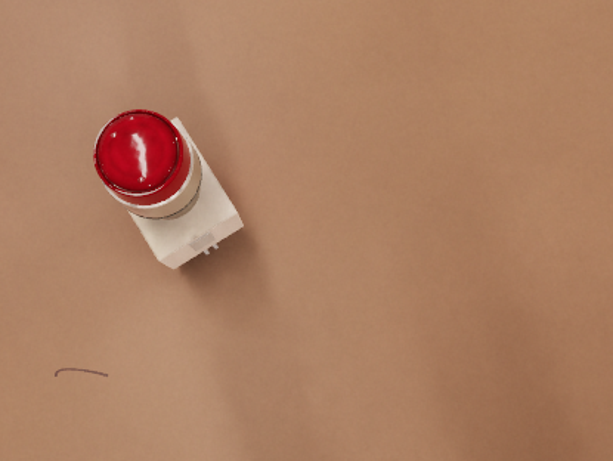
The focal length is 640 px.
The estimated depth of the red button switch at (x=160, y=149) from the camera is 0.168 m.
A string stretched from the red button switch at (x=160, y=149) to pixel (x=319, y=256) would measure 0.093 m.
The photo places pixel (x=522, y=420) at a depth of 0.234 m.
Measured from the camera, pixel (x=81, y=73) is 0.256 m away.
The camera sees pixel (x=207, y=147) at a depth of 0.251 m.
